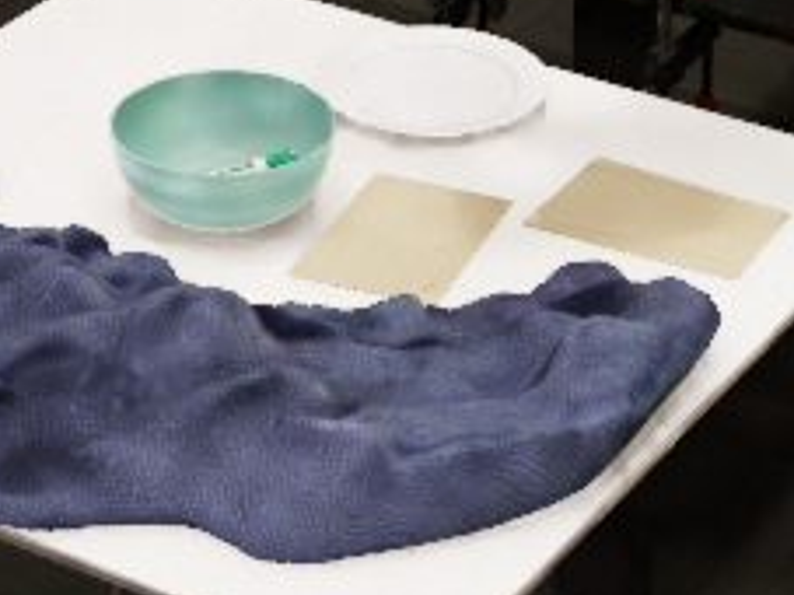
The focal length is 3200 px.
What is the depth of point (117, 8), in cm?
271.0
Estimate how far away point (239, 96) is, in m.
2.47
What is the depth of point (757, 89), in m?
4.13
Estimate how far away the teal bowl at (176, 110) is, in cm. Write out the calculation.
Physical size ≈ 16.2 cm
Opposite edges: (111, 150), (332, 150)
Size in pixels = 332 − 111 = 221 px
Depth = focal length × physical size ÷ size in pixels = 3200 × 16.2 ÷ 221 = 234.6 cm
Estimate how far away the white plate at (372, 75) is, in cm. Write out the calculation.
Physical size ≈ 18.8 cm
Opposite edges: (314, 82), (549, 82)
Size in pixels = 549 − 314 = 235 px
Depth = focal length × physical size ÷ size in pixels = 3200 × 18.8 ÷ 235 = 256.0 cm
